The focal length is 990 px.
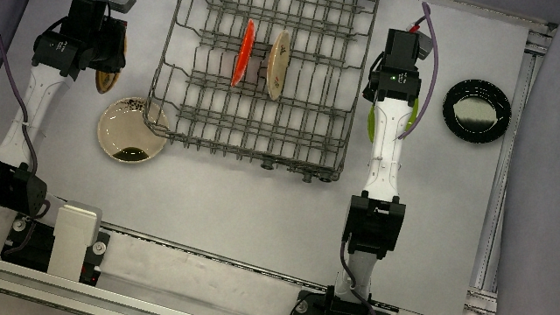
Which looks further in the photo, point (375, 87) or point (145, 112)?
point (145, 112)

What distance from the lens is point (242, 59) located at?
206.2 cm

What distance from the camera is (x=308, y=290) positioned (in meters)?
2.04

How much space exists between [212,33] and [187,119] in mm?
212

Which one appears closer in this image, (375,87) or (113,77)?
(375,87)

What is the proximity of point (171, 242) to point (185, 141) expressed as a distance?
0.21 metres

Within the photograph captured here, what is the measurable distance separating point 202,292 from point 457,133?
2.120 ft

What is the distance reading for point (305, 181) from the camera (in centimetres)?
207.2

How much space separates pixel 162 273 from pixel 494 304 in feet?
2.27

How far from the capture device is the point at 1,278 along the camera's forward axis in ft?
3.46

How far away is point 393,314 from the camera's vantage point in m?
2.03

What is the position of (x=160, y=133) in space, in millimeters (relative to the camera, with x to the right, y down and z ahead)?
(-258, -52, 2138)

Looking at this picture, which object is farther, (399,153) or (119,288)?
(119,288)

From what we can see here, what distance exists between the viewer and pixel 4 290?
105.4 cm

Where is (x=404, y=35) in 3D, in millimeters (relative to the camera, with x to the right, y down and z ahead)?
(218, -214, 1732)

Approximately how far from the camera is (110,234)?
6.781 feet

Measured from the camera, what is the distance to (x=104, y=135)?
2130 millimetres
